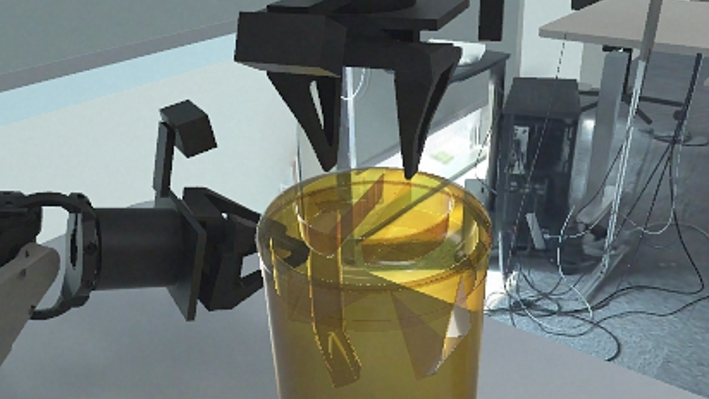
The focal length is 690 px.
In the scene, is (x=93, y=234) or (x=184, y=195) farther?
(x=184, y=195)

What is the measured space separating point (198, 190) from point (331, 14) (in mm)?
221

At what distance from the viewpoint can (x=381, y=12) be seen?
359mm

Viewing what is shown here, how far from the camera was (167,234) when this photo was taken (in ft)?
1.552

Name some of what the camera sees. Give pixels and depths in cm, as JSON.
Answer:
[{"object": "yellow jug lid", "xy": [388, 215], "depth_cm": 43.4}]

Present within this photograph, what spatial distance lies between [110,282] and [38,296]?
1.83 inches

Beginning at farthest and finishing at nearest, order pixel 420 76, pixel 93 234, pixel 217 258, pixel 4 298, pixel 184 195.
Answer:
pixel 184 195 > pixel 217 258 > pixel 93 234 > pixel 4 298 > pixel 420 76

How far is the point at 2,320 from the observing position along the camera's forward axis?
0.399 metres

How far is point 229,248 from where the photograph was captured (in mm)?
481

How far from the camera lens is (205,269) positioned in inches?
19.93

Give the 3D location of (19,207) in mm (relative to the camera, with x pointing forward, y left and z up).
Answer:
(425, 204, -5)

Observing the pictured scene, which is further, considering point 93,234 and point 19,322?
point 93,234

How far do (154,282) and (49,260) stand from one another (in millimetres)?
72

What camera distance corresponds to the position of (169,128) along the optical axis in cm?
46.3

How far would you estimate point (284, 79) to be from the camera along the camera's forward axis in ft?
1.261

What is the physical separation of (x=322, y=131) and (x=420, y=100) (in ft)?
0.247

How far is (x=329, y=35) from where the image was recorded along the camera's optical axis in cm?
29.9

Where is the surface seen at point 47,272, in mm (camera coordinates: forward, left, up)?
(432, 191, -45)
